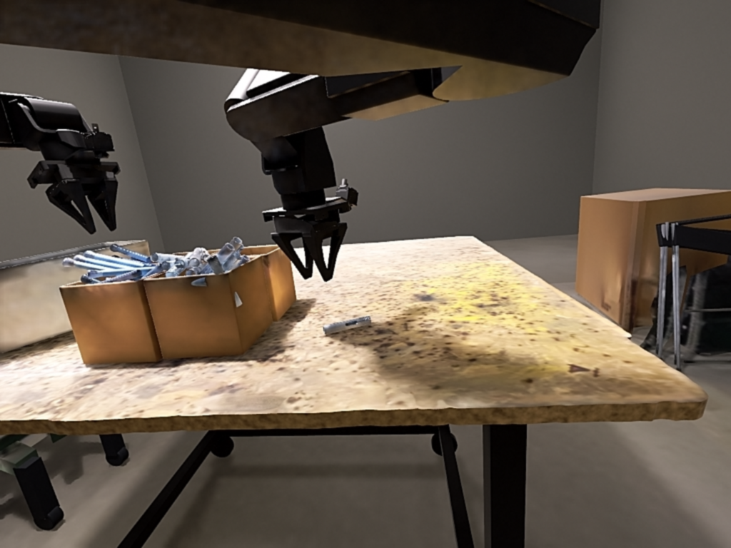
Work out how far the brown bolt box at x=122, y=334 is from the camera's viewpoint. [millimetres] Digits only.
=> 442
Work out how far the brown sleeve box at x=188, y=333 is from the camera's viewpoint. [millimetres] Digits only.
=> 441
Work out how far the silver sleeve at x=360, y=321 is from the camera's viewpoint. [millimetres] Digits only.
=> 503
